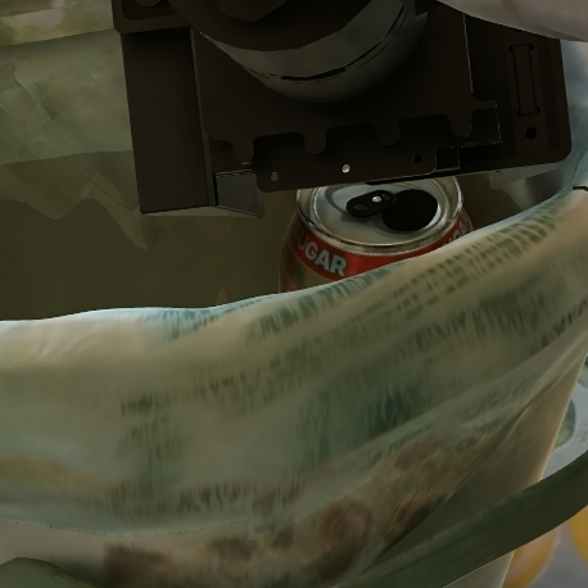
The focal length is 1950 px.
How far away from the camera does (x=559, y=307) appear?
54.0 centimetres

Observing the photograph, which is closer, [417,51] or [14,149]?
[417,51]

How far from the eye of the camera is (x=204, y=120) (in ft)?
1.761

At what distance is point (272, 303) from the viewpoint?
50.9 cm

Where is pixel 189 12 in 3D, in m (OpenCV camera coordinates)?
(-0.023, -0.062, 0.433)

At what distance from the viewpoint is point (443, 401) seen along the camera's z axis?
1.737 feet

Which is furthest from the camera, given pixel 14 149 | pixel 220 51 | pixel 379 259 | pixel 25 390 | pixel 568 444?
pixel 568 444

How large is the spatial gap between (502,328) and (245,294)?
19.3cm

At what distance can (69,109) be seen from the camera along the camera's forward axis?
0.654 metres

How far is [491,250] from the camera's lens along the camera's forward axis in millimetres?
527

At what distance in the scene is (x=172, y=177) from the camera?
0.562 metres

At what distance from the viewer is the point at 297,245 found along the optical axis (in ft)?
2.059

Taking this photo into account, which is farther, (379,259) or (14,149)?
(14,149)

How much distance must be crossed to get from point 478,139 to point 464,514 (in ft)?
0.419

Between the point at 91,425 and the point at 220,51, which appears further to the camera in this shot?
the point at 220,51

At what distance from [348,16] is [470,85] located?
0.105 metres

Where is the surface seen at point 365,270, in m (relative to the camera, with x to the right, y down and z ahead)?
(0.022, -0.007, 0.613)

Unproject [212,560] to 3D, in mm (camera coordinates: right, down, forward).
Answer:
(-23, 75, 551)

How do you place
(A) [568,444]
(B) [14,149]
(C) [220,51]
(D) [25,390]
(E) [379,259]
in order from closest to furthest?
1. (D) [25,390]
2. (C) [220,51]
3. (E) [379,259]
4. (B) [14,149]
5. (A) [568,444]

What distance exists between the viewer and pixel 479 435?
554 millimetres

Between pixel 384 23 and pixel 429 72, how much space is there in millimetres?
69

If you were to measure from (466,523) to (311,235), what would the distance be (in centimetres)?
10.9

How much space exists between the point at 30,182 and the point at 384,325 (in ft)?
0.633
